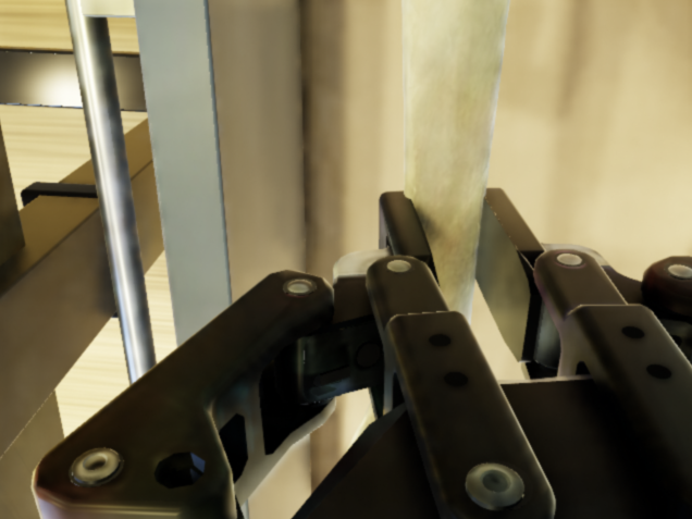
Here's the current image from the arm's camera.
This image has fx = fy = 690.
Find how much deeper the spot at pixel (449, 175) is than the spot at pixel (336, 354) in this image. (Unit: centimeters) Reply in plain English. Close to 3.4 cm.
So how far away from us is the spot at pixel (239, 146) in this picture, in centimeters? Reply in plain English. Its depth is about 24.5 cm.
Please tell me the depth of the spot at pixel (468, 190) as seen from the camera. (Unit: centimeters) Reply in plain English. Roughly 15.8 cm.
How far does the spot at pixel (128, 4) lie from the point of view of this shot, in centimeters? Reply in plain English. Estimated at 22.7 cm.
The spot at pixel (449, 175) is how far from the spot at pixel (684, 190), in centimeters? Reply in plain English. roughly 24.2 cm
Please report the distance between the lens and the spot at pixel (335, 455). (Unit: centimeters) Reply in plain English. Close to 45.6 cm.
